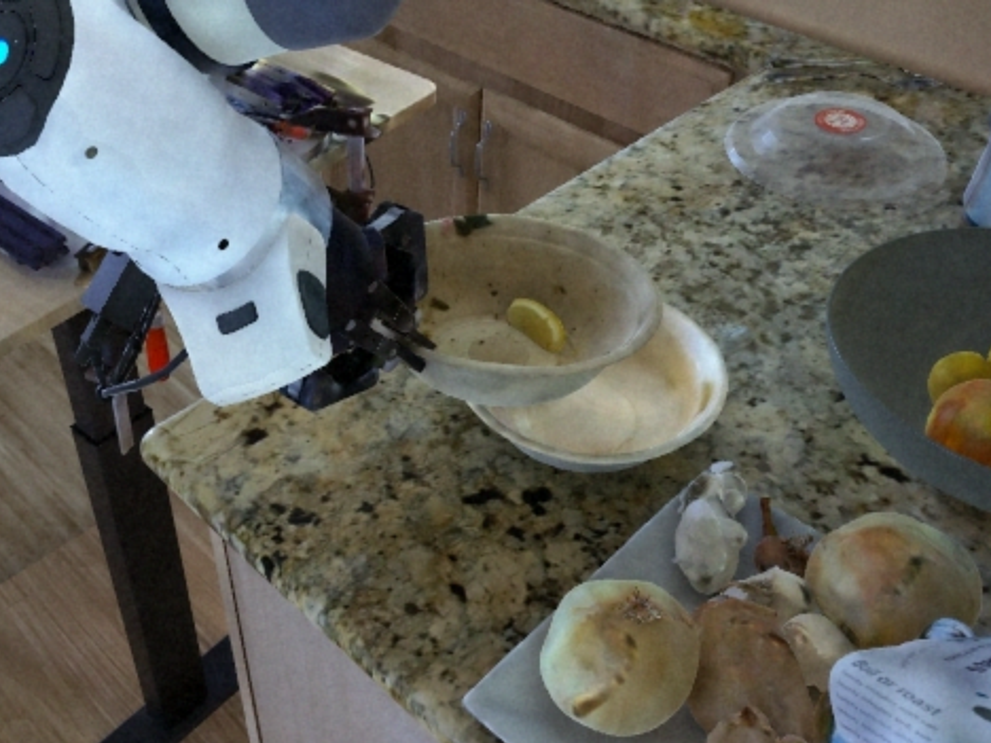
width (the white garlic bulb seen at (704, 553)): 43 millimeters
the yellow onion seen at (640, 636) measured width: 87 millimeters
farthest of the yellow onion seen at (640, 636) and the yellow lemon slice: the yellow lemon slice
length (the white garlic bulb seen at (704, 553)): 93 millimeters
